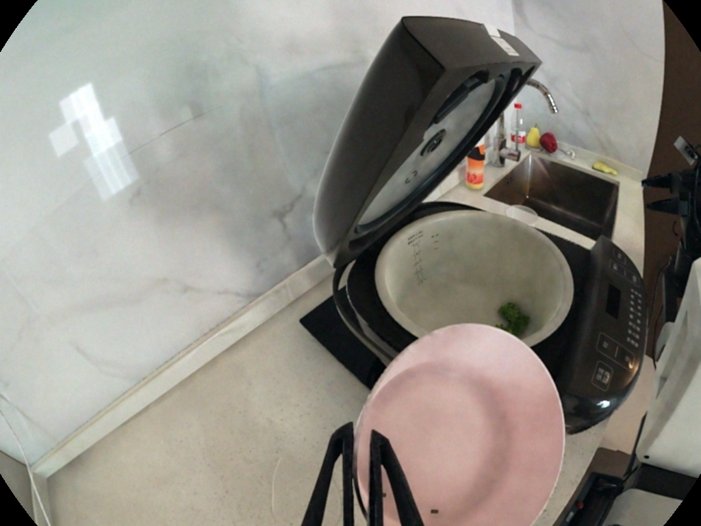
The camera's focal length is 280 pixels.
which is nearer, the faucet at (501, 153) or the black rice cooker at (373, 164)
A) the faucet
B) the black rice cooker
B
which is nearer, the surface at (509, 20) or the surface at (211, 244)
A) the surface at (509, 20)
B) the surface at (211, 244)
B
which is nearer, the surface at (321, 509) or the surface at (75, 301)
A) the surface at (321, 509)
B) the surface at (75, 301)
A
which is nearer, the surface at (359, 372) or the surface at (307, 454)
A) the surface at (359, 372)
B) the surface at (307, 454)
B
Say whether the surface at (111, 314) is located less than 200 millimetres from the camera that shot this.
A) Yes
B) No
B
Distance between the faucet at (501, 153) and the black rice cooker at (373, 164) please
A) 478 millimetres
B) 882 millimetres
B
